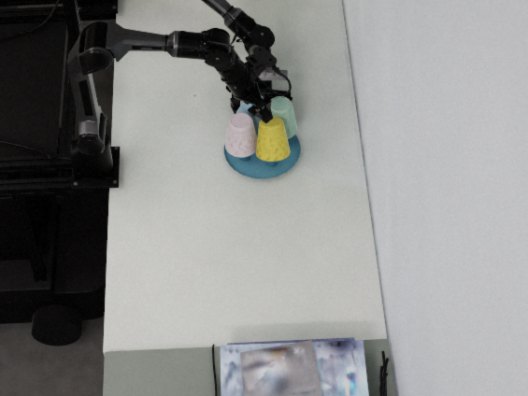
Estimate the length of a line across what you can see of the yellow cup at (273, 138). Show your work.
Actual size ≈ 7.1 cm
Opposite edges: (257, 142), (286, 136)
Apparent size = √((286 - 257)² + (142 - 136)²) = 30 px
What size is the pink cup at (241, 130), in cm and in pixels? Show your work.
Actual size ≈ 10.6 cm
Opposite edges: (241, 113), (241, 157)
Apparent size = 157 - 113 = 44 px
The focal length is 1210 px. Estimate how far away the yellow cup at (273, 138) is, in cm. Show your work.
Distance from the camera = focal length × actual size / apparent size = 1210 × 7.1 / 30 = 286.4 cm
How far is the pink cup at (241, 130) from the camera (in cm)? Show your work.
Distance from the camera = focal length × actual size / apparent size = 1210 × 10.6 / 44 = 291.5 cm
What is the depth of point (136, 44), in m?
2.55
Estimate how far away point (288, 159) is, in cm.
290.0
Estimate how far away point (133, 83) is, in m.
3.08
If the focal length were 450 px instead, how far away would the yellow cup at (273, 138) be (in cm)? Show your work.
Distance from the camera = focal length × actual size / apparent size = 450 × 7.1 / 30 = 106.5 cm
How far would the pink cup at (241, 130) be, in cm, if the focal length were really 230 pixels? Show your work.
Distance from the camera = focal length × actual size / apparent size = 230 × 10.6 / 44 = 55.4 cm
